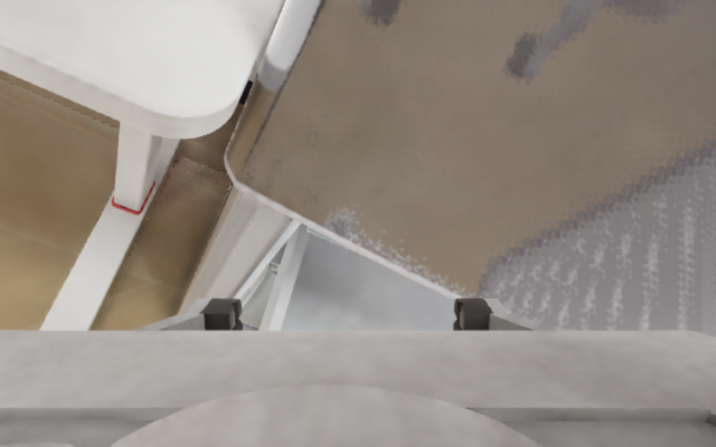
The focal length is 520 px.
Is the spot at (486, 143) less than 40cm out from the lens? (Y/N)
Y.
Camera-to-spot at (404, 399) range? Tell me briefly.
5.7cm or so.
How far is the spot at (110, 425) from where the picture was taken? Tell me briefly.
The depth is 9.8cm.
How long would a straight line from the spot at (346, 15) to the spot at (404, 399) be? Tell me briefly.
roughly 15.5cm
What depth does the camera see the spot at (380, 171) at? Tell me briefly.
It's 24.4cm away.
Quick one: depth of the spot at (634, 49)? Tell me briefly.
Approximately 16.0cm.
